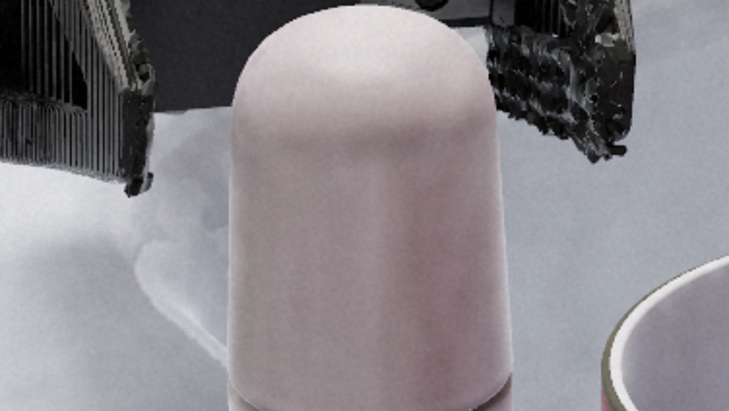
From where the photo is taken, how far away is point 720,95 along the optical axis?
949 mm

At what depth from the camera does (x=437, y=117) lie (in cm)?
61.4

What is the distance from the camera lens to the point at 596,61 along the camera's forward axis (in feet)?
2.106

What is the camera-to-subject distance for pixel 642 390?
590 millimetres

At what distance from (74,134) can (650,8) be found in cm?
31.0

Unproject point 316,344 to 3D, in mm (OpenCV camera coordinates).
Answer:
(-6, 19, 624)

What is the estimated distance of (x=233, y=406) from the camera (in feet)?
2.103

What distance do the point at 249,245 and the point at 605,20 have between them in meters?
0.060

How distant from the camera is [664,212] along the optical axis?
0.946 meters

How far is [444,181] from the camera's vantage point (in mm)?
617

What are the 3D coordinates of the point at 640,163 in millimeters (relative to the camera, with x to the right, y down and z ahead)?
(56, -8, 941)

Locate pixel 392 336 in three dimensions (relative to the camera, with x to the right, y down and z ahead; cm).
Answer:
(0.4, 1.8, 62.2)

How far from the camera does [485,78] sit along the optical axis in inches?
24.61

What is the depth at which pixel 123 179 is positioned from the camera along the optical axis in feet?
2.080
